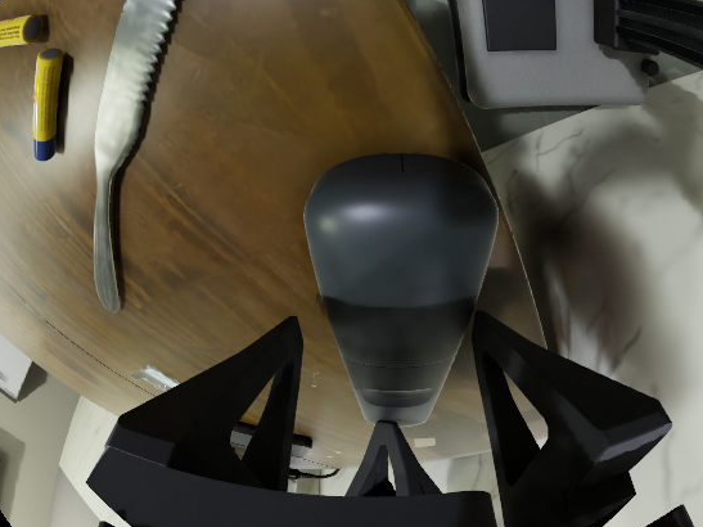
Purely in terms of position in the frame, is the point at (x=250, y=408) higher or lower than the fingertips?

lower

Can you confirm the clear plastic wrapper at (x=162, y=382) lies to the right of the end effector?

no

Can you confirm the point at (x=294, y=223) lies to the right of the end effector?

no

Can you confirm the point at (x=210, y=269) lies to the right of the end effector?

no

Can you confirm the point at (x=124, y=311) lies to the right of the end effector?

no

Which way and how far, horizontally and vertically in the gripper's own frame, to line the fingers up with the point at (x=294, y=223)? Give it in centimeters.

3.0 cm left, then 4.0 cm up

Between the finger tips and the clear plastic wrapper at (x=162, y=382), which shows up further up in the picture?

the finger tips

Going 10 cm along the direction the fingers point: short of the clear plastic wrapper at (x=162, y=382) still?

no

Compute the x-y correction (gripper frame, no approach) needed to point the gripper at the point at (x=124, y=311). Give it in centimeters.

16.0 cm left, then 2.0 cm down

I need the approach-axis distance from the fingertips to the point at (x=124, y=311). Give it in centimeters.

2.6 cm

